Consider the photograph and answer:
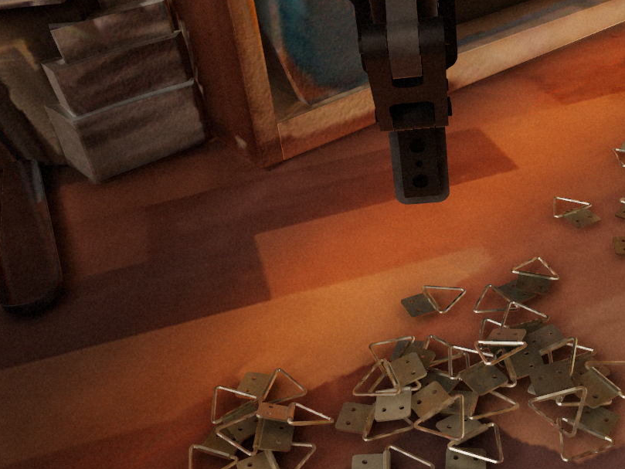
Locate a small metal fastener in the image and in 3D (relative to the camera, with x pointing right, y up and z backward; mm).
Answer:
(270,414), at (-16, -70, -307)

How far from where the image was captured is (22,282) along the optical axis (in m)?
0.42

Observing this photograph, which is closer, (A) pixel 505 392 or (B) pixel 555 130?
(A) pixel 505 392

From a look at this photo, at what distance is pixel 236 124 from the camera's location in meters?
0.50

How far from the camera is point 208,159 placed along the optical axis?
0.53m

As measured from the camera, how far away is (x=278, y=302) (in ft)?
1.26

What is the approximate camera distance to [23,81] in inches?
20.02

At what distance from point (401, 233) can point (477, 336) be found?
3.58 inches

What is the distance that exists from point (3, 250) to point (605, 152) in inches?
13.82

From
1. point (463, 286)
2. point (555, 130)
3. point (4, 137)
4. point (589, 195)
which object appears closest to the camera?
point (463, 286)

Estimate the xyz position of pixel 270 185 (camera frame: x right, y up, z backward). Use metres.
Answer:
(-0.026, 0.030, -0.483)

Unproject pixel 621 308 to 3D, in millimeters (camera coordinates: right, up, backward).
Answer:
(136, -33, -345)

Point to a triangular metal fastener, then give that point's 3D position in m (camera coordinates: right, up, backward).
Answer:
(429, 304), at (0.054, -0.032, -0.362)

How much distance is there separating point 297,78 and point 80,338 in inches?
8.18

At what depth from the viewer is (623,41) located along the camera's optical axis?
0.58 m

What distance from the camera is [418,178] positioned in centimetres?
31.3

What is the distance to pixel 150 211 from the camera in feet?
1.57

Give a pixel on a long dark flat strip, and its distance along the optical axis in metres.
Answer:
(18, 288), 0.412 metres

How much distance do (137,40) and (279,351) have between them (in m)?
0.24

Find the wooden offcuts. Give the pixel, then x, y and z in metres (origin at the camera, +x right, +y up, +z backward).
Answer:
(134, 53), at (-0.111, 0.113, -0.491)

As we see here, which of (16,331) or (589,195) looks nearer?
(16,331)
